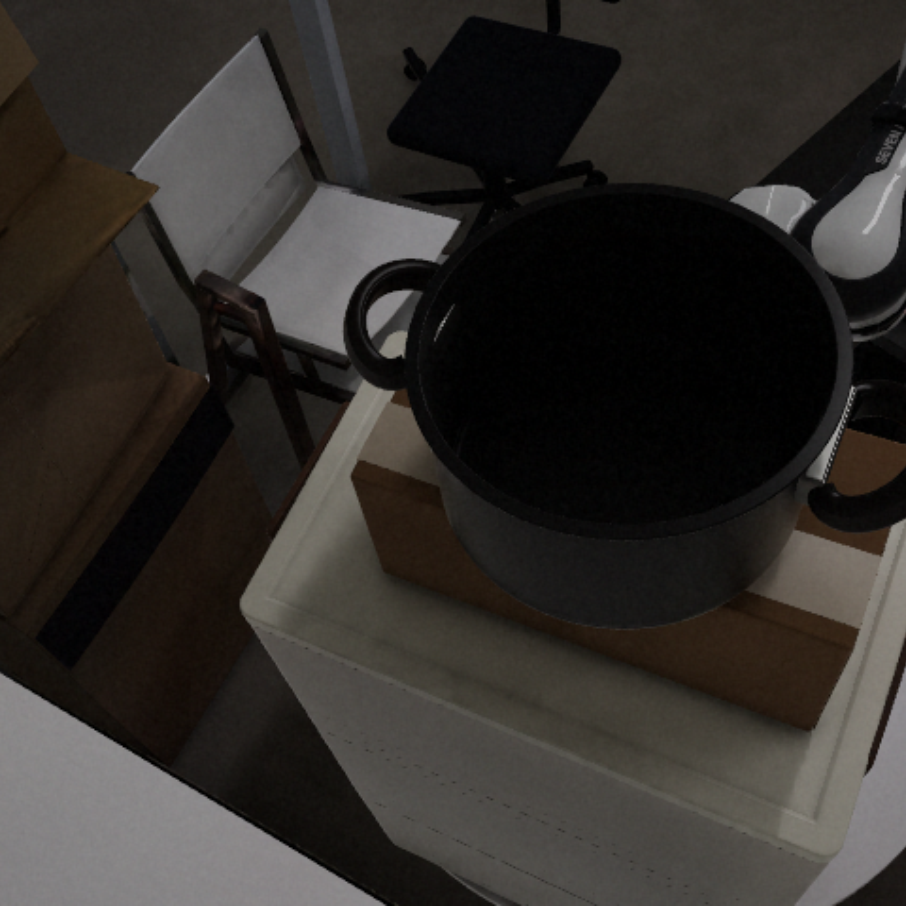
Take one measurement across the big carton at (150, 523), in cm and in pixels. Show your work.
True size: about 64.6 cm
Edges: (17, 674), (232, 432)
Size in the image = sqrt((232 - 17)^2 + (674 - 432)^2) = 324 px
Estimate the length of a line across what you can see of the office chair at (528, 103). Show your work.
True size: about 51.6 cm
Edges: (415, 150), (619, 66)
Size in the image = sqrt((619 - 415)^2 + (150 - 66)^2) = 221 px
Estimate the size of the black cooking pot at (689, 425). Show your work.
True size: about 24.2 cm
Edges: (439, 487), (841, 299)
Size in the image = sqrt((841 - 439)^2 + (487 - 299)^2) = 444 px
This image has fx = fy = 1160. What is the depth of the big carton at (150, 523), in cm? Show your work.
Depth = focal length * true size / size in the image = 1160 * 64.6 / 324 = 231.3 cm
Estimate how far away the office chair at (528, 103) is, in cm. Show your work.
Depth = focal length * true size / size in the image = 1160 * 51.6 / 221 = 270.8 cm
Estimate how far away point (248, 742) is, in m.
2.52
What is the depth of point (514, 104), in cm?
270.5
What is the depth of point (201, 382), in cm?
208.5
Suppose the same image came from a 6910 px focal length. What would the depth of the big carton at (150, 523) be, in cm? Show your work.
Depth = focal length * true size / size in the image = 6910 * 64.6 / 324 = 1377.7 cm
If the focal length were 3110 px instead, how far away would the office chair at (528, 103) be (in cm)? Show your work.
Depth = focal length * true size / size in the image = 3110 * 51.6 / 221 = 726.1 cm
